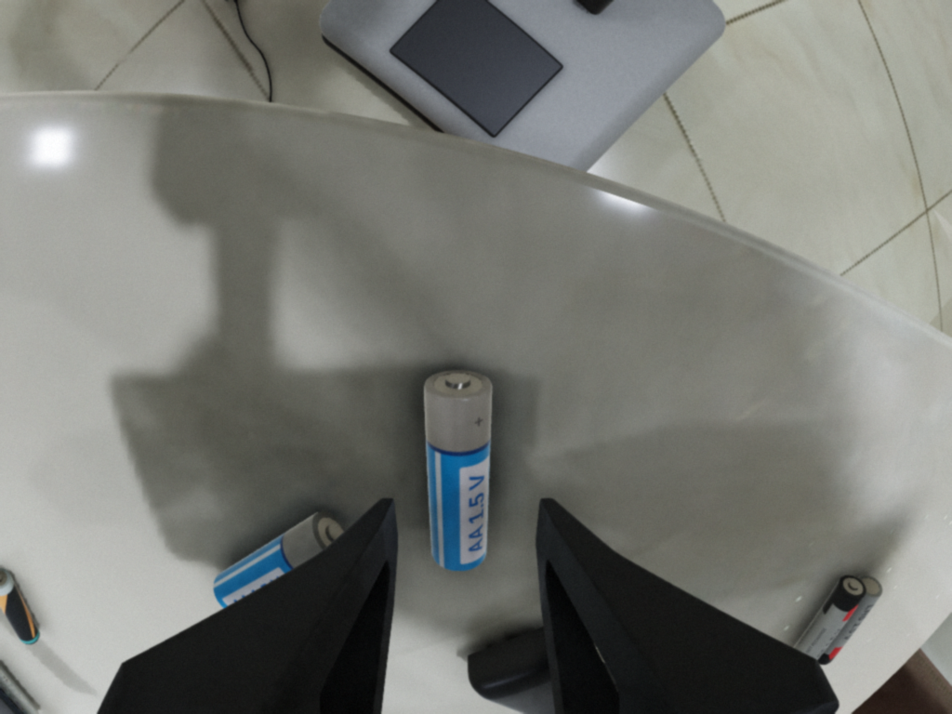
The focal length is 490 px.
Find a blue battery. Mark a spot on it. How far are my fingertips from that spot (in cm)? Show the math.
Where the fingertips would meet: pixel (467, 519), depth: about 11.1 cm
Blue battery: pixel (461, 459), depth: about 10.0 cm
Forward = object depth - fingertip depth = 10.0 - 11.1 = -1.1 cm
Right of the fingertips: about -0.1 cm
Down from the fingertips: about -1.7 cm
Total distance = sqrt(forward^2 + right^2 + down^2) = sqrt((-1.1)^2 + (-0.1)^2 + (-1.7)^2) = 2.0 cm
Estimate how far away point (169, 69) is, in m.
0.73
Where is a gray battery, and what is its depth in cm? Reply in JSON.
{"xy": [843, 603], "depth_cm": 14.0}
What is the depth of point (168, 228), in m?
0.09
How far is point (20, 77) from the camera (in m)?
0.67
